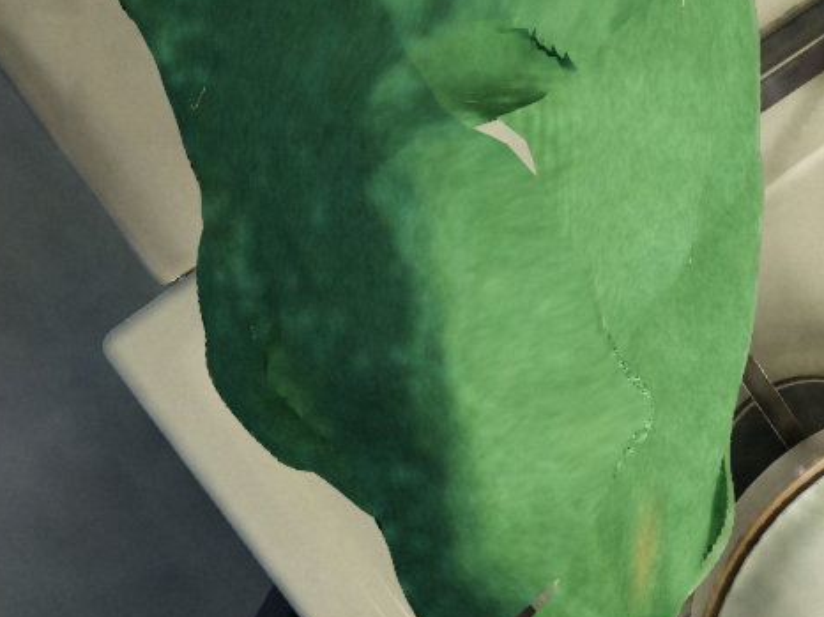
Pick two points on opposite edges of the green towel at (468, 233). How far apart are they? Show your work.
True span ≈ 10.6 cm
Edges: (196, 290), (763, 172)
Span in pixels = √((763 - 196)² + (290 - 172)²) = 579 px
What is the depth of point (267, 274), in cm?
19.1
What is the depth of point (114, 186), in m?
0.412
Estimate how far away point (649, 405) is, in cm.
17.8
